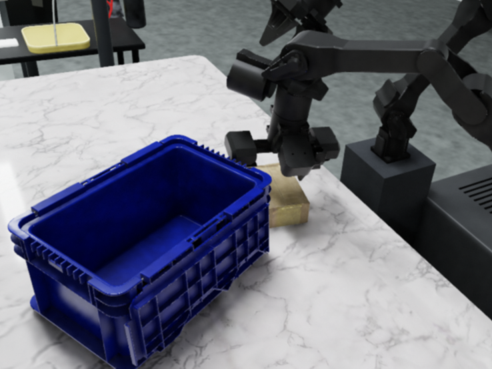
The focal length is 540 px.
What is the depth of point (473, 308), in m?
0.816
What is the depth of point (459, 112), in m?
0.721
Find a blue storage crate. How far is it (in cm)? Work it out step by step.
Location: (79, 241)
Opposite edges: (36, 312), (271, 189)
Size in the image = √((271 − 36)² + (312 − 189)²) = 265 px
Real size ≈ 34.9 cm
Distance from the camera = focal length × real size / size in the image = 540 × 34.9 / 265 = 71.1 cm
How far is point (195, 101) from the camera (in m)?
1.269
